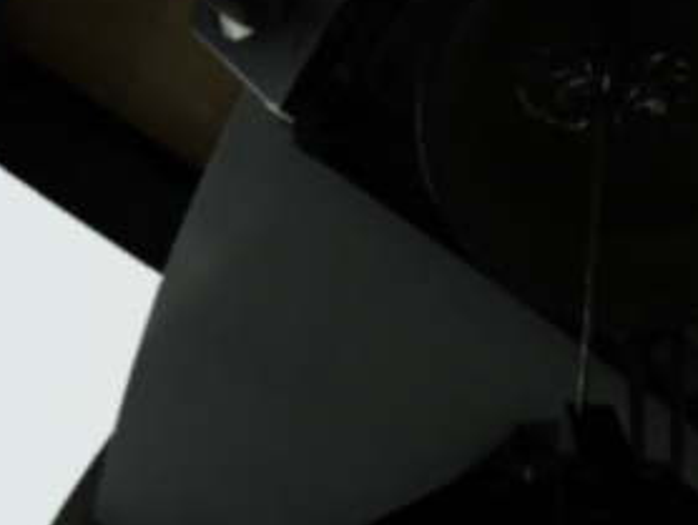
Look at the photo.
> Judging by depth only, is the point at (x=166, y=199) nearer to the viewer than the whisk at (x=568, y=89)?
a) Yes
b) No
b
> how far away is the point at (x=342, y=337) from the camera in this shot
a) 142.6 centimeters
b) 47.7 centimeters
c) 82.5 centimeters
b
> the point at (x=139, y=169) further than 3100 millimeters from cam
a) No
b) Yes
a
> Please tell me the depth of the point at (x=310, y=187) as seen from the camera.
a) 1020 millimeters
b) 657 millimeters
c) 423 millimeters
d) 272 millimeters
c
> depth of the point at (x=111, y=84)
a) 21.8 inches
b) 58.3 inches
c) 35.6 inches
b
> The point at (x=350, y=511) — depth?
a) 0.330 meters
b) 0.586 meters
b
